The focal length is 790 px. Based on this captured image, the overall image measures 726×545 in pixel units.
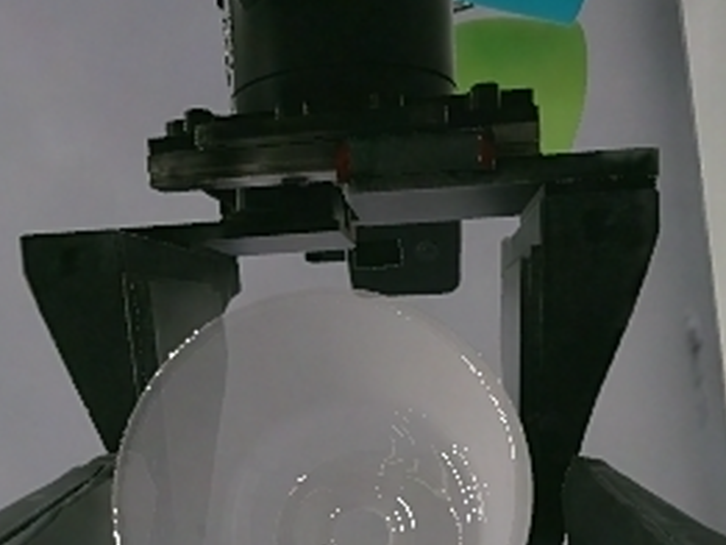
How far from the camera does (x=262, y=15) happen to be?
189 mm

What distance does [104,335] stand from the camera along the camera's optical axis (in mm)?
161

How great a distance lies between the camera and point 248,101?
192 mm

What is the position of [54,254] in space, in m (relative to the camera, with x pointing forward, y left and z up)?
(0.163, 0.064, 0.003)

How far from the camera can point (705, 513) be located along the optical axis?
25.69 inches

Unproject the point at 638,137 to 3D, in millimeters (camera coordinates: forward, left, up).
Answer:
(777, -255, 120)

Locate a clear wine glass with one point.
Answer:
(363,454)

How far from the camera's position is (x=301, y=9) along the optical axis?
0.604 feet

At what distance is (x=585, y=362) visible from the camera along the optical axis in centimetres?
15.1

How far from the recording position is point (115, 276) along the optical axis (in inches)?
6.36

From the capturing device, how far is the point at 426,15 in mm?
192
